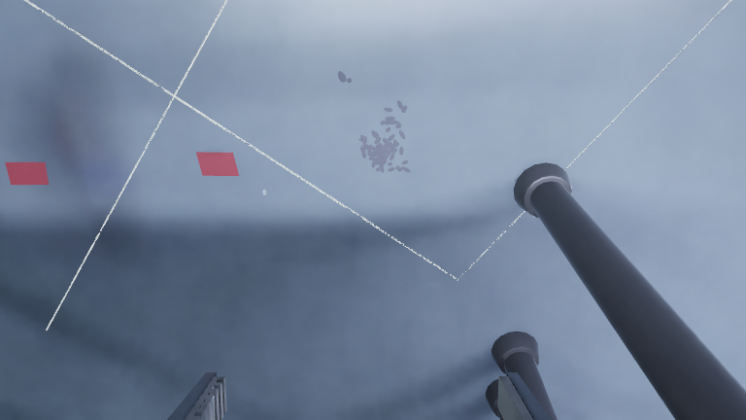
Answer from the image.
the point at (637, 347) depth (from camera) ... 39 cm
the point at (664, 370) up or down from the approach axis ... down
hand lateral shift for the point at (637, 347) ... right by 22 cm
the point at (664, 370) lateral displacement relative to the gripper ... right by 22 cm
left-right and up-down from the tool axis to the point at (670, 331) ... right by 23 cm / down by 6 cm
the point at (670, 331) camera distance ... 38 cm
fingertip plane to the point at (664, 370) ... 18 cm
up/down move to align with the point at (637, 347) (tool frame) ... down by 8 cm
